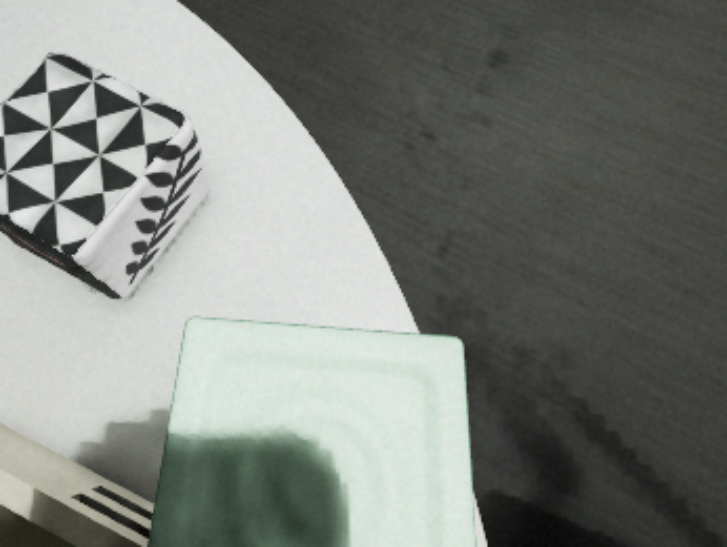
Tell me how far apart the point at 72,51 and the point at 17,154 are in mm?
150

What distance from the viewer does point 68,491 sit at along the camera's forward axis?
195mm

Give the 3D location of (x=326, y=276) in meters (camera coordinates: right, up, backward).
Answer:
(-0.023, 0.004, -0.267)

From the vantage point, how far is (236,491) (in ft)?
0.30

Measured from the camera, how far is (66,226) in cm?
17.3

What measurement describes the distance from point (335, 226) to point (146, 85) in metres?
0.15

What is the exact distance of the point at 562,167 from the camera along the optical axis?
111.8 centimetres

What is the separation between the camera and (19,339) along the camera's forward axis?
0.24m

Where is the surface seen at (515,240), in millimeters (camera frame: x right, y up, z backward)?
(289, 92, -1065)

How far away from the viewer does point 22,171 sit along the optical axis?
0.17 meters

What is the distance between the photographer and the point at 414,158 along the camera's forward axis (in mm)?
1081

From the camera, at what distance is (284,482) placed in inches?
3.64

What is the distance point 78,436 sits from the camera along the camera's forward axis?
0.23 m

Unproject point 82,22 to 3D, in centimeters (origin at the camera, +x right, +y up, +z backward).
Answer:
(-19.1, 17.0, -28.3)
